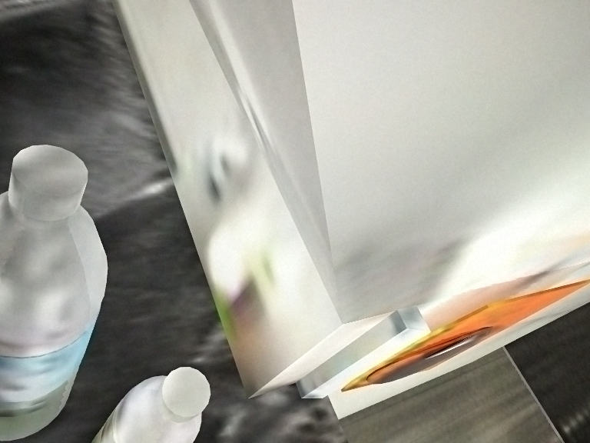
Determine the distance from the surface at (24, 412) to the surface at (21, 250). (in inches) 6.6
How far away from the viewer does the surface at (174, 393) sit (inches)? 10.5
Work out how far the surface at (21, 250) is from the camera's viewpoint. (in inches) 8.4
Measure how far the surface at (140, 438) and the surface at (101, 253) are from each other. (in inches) 4.7
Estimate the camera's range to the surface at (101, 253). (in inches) 10.2
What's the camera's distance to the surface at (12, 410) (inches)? 12.1
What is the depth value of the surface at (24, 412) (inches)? 12.4
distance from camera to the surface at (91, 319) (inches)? 10.9
